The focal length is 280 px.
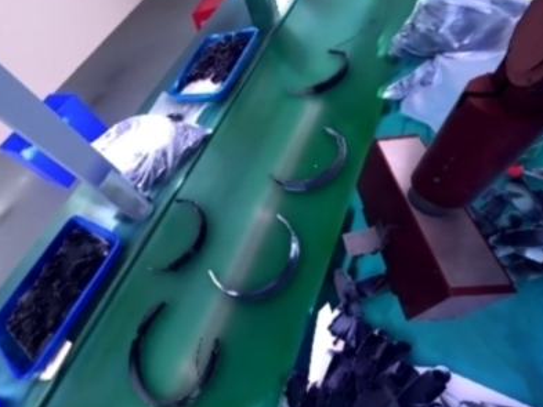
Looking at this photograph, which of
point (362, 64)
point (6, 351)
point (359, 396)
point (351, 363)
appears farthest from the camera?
point (362, 64)

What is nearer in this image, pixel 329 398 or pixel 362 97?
pixel 329 398

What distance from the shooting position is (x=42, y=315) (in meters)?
0.535

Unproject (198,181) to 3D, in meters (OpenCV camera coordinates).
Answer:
(-0.202, -0.059, 0.696)

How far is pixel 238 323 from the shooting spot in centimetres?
49.8

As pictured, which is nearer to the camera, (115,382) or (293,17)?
(115,382)

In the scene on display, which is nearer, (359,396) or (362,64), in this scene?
(359,396)

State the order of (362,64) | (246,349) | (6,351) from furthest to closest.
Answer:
(362,64), (6,351), (246,349)

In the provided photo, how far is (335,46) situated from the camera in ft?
2.721

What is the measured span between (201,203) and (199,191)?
3.9 centimetres

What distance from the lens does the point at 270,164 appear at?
2.179 feet

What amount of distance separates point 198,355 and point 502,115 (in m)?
0.507

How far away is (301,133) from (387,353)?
0.465 m

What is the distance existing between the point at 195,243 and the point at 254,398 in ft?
0.920

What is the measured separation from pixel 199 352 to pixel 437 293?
399 millimetres

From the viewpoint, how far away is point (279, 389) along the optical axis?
1.438ft

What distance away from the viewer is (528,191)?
0.484 m

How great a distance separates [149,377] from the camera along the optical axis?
482mm

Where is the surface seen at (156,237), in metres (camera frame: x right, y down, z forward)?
(-0.287, 0.082, 0.636)

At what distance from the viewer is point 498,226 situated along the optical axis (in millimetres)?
475

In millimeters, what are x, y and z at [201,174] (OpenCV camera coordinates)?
(-198, -77, 706)

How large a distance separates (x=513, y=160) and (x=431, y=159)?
1.61 inches

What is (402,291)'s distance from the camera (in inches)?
11.70
